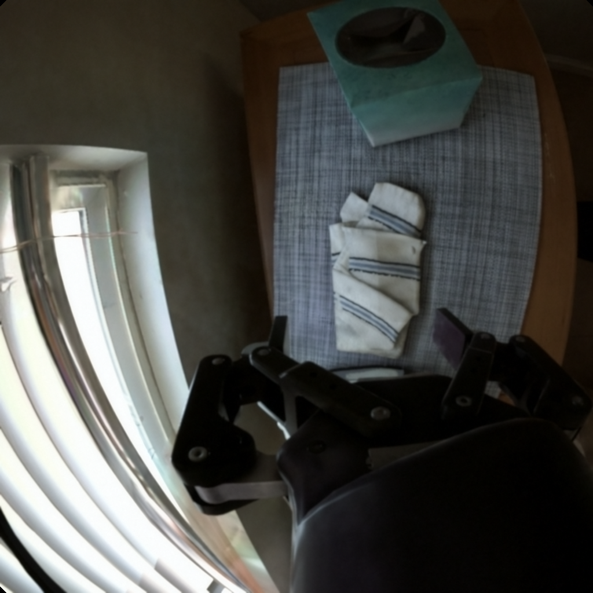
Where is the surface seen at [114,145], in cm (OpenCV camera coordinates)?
(-19.5, -16.1, 23.3)

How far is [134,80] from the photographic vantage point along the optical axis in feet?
0.768

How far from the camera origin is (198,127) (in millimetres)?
354

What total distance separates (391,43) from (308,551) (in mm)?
387

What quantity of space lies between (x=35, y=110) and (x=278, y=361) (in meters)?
0.299

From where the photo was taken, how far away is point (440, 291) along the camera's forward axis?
0.307 meters

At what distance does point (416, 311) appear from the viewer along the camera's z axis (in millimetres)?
316

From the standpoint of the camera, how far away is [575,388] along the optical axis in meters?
0.065

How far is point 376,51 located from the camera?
0.765 ft

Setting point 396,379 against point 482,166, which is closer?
point 396,379

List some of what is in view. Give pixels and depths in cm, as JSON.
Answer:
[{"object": "teal tissue box", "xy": [410, 41], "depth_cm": 15.4}, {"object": "white towel", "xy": [377, 284], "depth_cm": 32.3}]

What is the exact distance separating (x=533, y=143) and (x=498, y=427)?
0.355 meters

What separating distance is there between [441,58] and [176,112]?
12.95 inches

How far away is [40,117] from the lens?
14.6 cm

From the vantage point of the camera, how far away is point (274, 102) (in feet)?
1.038

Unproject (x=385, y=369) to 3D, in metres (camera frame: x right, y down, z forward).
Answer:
(0.113, 0.092, 0.340)

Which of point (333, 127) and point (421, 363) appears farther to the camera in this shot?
point (421, 363)

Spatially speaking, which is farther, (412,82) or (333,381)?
(412,82)
